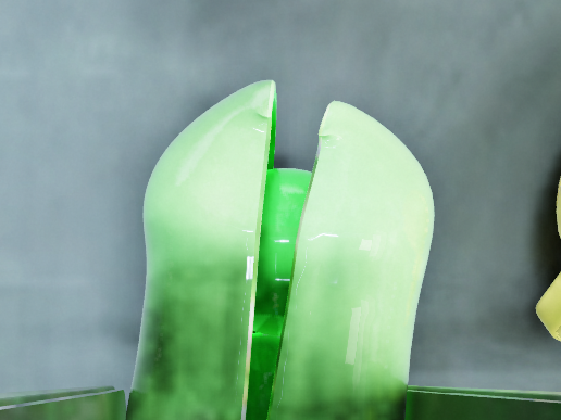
Input: Are the gripper fingertips closer than 2 centimeters to point (139, 218)? Return a boolean.
Output: False
Input: Along the gripper's forward direction, how far do the fingertips have left to point (501, 256)?
Output: About 2.2 centimeters
Input: Is point (501, 256) leftward or rightward of the gripper?
Output: Right
